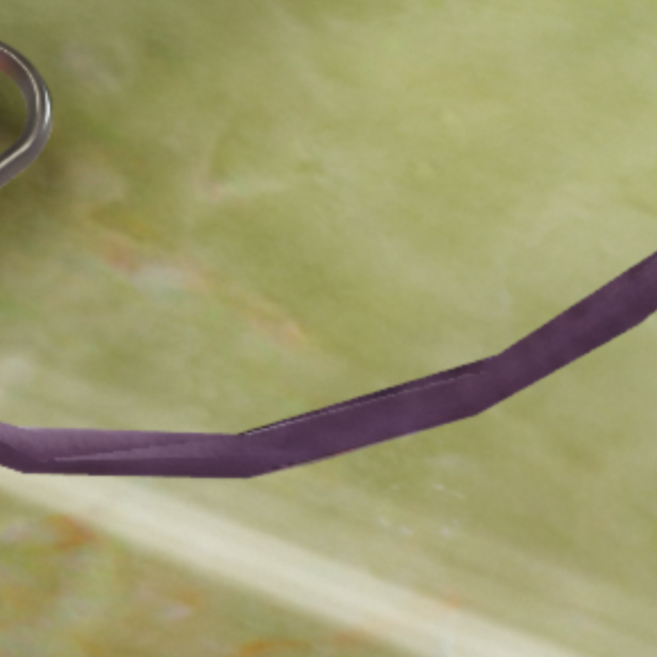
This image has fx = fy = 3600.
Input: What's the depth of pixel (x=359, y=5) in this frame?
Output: Around 600 millimetres.
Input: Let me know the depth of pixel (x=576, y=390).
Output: Around 561 millimetres.
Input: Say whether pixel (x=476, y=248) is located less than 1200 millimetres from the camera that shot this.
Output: Yep.
